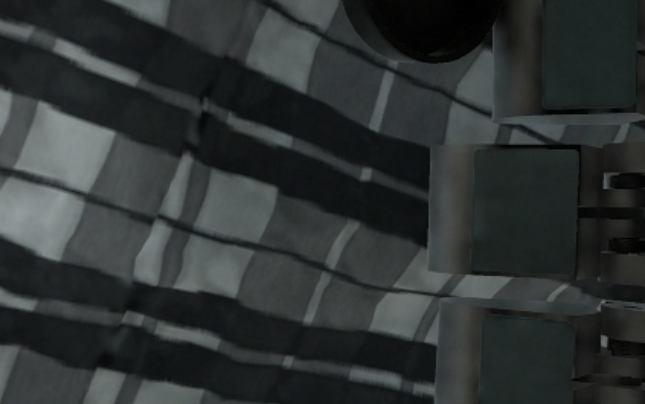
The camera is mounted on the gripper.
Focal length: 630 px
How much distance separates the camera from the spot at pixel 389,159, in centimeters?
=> 17.5 cm.
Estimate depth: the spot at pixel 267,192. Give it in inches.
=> 6.3 in.
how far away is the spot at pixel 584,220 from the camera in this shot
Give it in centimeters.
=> 11.6 cm.
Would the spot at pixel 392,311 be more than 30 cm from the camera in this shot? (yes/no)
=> No.
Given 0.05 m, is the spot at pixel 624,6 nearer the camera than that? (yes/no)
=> No.
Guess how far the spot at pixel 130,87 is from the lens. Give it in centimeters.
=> 14.2 cm.
